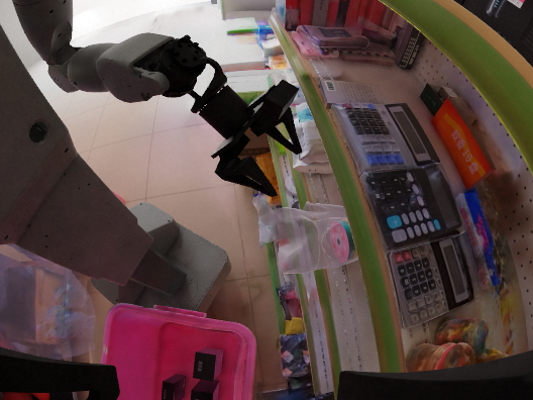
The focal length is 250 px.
What's the distance between the gripper's fingertips and the grey calculator at (370, 133)?
16.5in

What's the distance between the gripper's fingertips and the black calculator at (396, 199)?
13.7in

What's the distance between the gripper's fingertips and pixel (25, 87)?
12.3in

What's the distance between the gripper's fingertips and pixel (254, 126)?
11.9in

What's the distance between the gripper's fingertips and pixel (472, 229)?
17.6in

